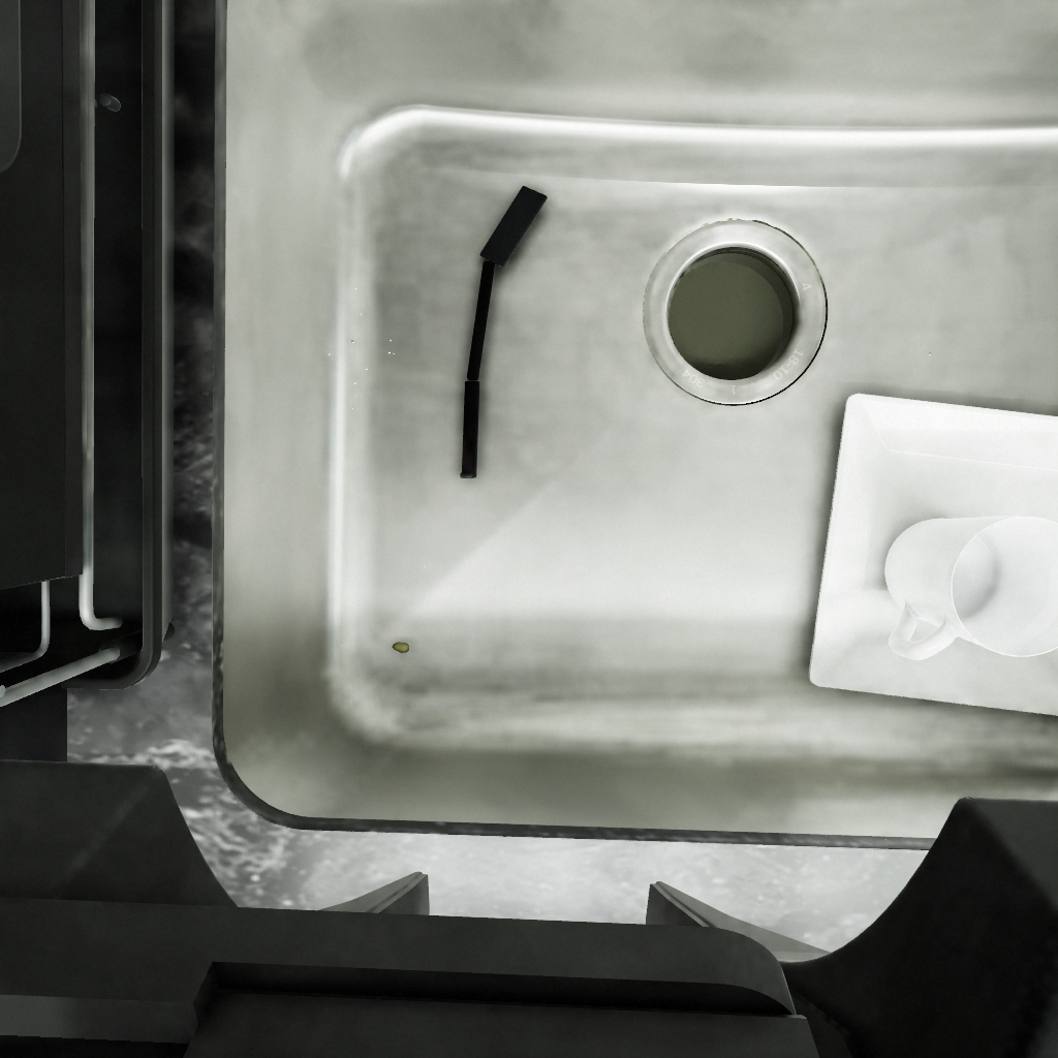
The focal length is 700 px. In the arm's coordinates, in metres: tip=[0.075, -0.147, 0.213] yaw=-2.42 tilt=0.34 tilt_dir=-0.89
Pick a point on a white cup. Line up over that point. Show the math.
White cup: pixel (1009, 565)
Spot straight below the gripper: (535, 620)
Error right in the picture ~ 0.280 m
Error up in the picture ~ 0.047 m
Picture right, in the arm's axes = (cos(yaw), sin(yaw)) = (cos(-2.42), sin(-2.42)) = (-0.751, -0.661)
Picture up, in the arm's axes = (-sin(yaw), cos(yaw)) = (0.661, -0.751)
Move = error right * picture right + error up * picture up = 0.280 * (-0.751, -0.661) + 0.047 * (0.661, -0.751) = (-0.179, -0.220) m
Target = tip + move = (0.075, -0.147) + (-0.179, -0.220) = (-0.104, -0.367) m
Length of the move = sqrt((-0.179)**2 + (-0.220)**2) = 0.284 m
Already lined up (within 0.02 m)? 0.284 >= 0.02, so no
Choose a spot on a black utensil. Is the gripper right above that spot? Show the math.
Black utensil: pixel (512, 226)
Spot straight below the gripper: (535, 620)
Error right in the picture ~ -0.021 m
Error up in the picture ~ 0.246 m
Picture right, in the arm's axes = (cos(yaw), sin(yaw)) = (cos(-2.42), sin(-2.42)) = (-0.751, -0.661)
Picture up, in the arm's axes = (-sin(yaw), cos(yaw)) = (0.661, -0.751)
Move = error right * picture right + error up * picture up = -0.021 * (-0.751, -0.661) + 0.246 * (0.661, -0.751) = (0.178, -0.171) m
Target = tip + move = (0.075, -0.147) + (0.178, -0.171) = (0.253, -0.318) m
Length of the move = sqrt(0.178**2 + (-0.171)**2) = 0.247 m
Lined up (within 0.02 m)? 0.247 >= 0.02, so no
